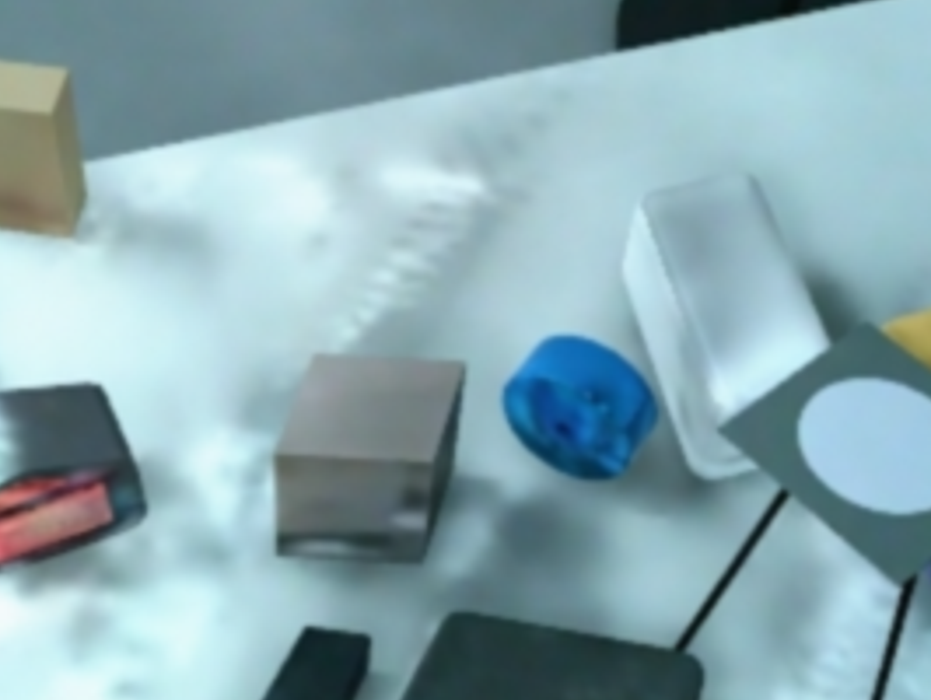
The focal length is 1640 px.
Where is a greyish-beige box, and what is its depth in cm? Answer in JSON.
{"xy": [400, 428], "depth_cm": 83.3}
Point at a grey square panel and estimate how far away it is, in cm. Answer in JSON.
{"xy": [901, 432], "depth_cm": 79.6}
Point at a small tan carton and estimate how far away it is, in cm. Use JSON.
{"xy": [8, 134], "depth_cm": 98.8}
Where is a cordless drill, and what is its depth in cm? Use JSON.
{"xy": [75, 449], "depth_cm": 85.5}
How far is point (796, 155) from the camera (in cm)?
109.5
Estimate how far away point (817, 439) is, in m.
0.794
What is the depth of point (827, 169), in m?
1.087
